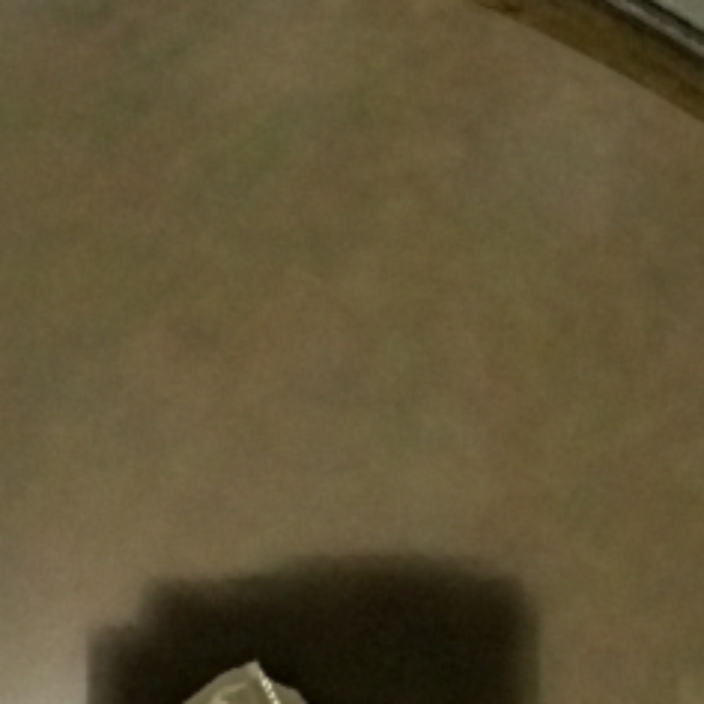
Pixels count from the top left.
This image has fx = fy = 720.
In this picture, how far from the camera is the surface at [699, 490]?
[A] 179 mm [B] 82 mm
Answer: A
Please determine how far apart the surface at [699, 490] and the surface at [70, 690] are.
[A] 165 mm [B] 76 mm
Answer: A
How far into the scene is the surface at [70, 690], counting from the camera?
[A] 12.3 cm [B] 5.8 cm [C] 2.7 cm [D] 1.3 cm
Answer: A
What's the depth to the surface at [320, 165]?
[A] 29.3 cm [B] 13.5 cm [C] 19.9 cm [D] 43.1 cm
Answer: C
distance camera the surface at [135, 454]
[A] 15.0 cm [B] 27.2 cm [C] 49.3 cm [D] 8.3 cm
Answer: A
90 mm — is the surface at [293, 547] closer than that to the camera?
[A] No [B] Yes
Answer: A
